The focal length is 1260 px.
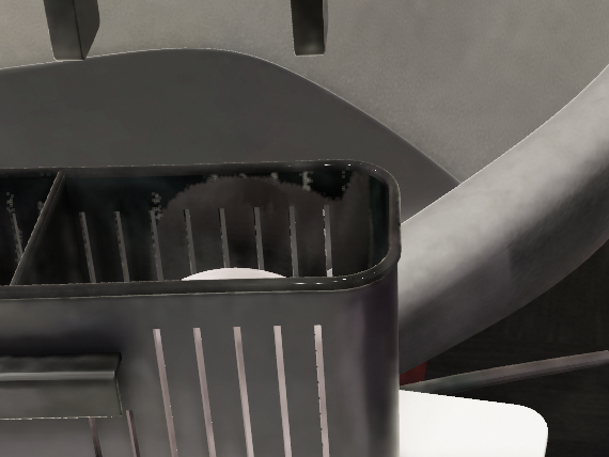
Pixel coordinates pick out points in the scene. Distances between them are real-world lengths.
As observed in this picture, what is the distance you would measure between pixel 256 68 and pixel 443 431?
0.847m

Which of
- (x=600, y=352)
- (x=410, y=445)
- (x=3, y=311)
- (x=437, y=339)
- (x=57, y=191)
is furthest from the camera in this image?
(x=600, y=352)

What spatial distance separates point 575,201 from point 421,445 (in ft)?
1.291

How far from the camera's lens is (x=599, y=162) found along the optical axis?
2.542 feet

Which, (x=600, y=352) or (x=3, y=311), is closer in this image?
(x=3, y=311)

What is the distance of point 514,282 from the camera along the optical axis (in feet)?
2.618

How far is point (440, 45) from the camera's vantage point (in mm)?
1125

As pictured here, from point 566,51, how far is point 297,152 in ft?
0.875

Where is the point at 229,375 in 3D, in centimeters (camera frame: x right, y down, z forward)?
(-1.9, 3.7, 32.3)

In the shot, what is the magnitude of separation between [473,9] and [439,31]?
0.052 metres

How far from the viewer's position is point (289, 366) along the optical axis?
321 mm

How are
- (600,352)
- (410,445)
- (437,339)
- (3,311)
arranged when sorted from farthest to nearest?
(600,352) → (437,339) → (410,445) → (3,311)

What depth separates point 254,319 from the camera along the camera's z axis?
0.313 meters

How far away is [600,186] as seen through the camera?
2.590 ft

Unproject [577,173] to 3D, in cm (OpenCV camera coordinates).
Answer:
(16.8, -3.4, 76.7)

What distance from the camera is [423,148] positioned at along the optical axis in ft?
3.679

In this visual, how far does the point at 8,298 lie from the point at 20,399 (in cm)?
2.6

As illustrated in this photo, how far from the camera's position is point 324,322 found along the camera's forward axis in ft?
1.027

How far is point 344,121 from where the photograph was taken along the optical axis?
1152mm

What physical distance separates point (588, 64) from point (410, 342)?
31.7 cm

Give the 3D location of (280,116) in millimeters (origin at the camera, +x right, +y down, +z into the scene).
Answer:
(-22, -104, 1175)

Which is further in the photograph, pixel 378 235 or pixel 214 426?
pixel 378 235
